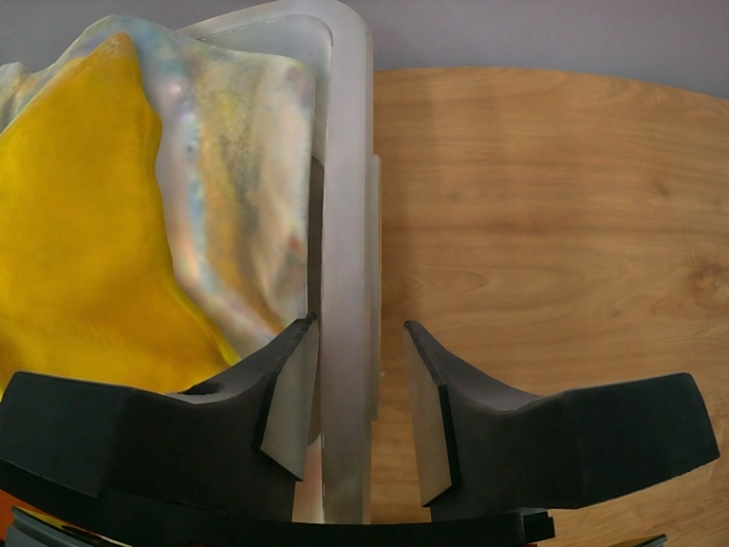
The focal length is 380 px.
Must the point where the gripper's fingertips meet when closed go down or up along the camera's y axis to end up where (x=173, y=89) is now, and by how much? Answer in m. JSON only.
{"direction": "up", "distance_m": 0.089}

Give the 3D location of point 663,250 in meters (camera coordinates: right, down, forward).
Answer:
(0.194, -0.015, 0.190)

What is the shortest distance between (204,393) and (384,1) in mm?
225

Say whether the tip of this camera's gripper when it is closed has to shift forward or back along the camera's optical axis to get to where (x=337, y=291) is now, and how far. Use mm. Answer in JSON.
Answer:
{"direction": "back", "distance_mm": 26}

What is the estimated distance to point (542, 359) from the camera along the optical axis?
0.198 metres

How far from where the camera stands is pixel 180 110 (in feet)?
0.416

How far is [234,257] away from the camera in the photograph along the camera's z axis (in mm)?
133

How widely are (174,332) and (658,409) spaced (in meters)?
0.134

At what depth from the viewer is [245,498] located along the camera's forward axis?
0.063 m

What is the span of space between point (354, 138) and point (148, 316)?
0.095 m

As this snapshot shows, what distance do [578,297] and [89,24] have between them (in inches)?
14.30

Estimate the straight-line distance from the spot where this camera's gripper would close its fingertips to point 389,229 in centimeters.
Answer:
9.2

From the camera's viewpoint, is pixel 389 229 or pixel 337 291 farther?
pixel 389 229

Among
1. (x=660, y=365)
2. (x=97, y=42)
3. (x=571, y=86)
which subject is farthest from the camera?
(x=571, y=86)

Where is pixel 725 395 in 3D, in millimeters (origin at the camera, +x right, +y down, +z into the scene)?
(255, 86, 168)

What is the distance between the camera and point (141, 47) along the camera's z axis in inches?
4.54

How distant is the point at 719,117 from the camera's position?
18.7 centimetres

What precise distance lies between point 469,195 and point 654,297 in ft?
0.454

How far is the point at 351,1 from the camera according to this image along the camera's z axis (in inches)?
7.29

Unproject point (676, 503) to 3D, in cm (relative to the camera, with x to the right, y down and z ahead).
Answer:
(22.1, 16.3, 16.4)

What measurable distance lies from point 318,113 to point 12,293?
0.166m

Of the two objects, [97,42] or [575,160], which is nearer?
[97,42]

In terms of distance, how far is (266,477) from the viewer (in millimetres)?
78

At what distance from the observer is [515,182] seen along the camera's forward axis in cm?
21.2

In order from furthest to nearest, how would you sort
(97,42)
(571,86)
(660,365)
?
(571,86) → (660,365) → (97,42)

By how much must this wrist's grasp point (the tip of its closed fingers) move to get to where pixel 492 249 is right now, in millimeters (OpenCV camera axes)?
(76, -30, 69)
